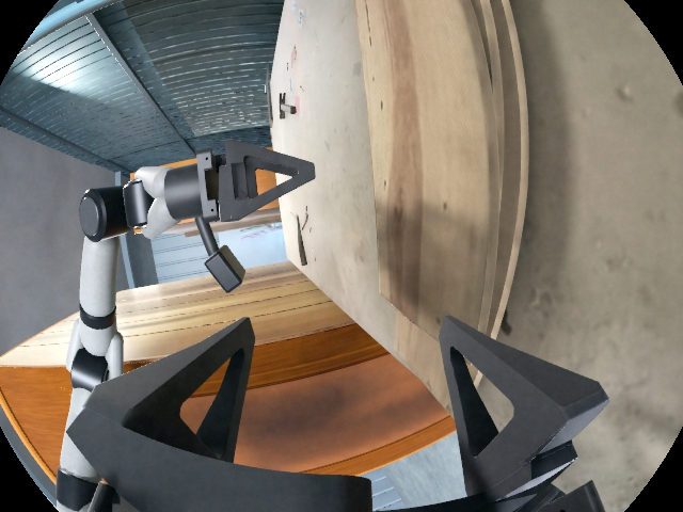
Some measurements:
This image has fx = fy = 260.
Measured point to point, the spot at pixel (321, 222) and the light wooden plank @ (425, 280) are 50 cm apart.
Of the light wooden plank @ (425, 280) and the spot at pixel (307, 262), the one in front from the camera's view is the light wooden plank @ (425, 280).
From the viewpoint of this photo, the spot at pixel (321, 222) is 68 cm away.
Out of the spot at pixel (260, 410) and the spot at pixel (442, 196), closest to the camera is the spot at pixel (442, 196).
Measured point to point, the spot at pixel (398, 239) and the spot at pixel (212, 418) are 20 cm apart.
